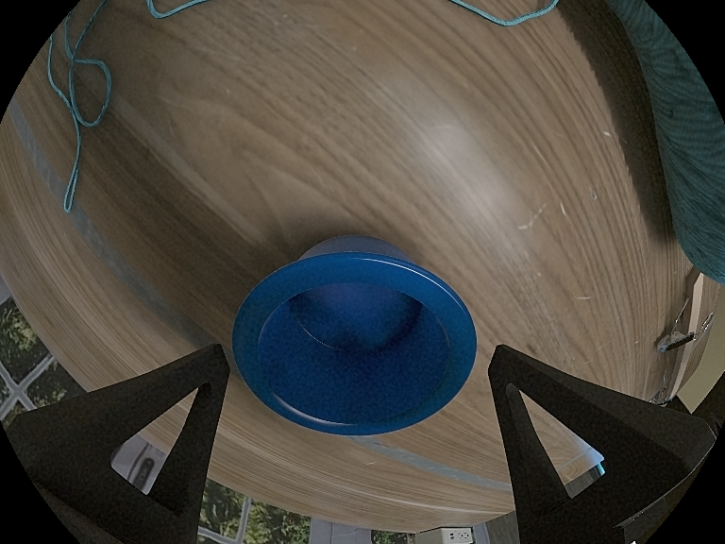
How far is the blue bowl at [314, 339] to the surface at [412, 372]? Answer: About 5.1 centimetres.
Is the hanger at [658, 348] further back in the scene than the loose yarn at [70, 182]? Answer: Yep.
In terms of distance from the camera, by what margin does the surface at [267, 490] exceed the surface at [412, 372]? Answer: About 13.8 centimetres.
Which has the lower depth value, the surface at [264, 348] or the blue bowl at [314, 339]? Answer: The surface at [264, 348].
